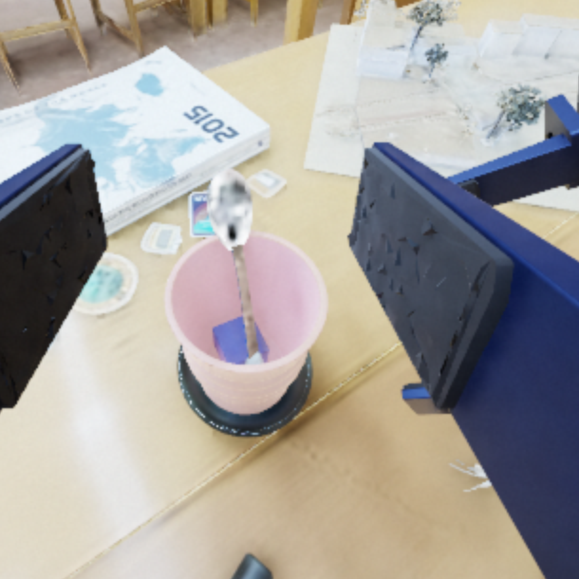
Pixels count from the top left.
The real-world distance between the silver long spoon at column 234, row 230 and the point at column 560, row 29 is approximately 0.607m.
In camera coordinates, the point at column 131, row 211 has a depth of 0.333m.
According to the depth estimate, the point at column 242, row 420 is 0.255m from the camera.
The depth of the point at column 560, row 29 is 0.549m.
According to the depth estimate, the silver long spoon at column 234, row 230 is 0.202m from the camera.
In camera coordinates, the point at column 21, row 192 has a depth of 0.054m.
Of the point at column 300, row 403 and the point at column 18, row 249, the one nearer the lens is the point at column 18, row 249.
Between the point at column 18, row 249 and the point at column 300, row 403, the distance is 0.222m.
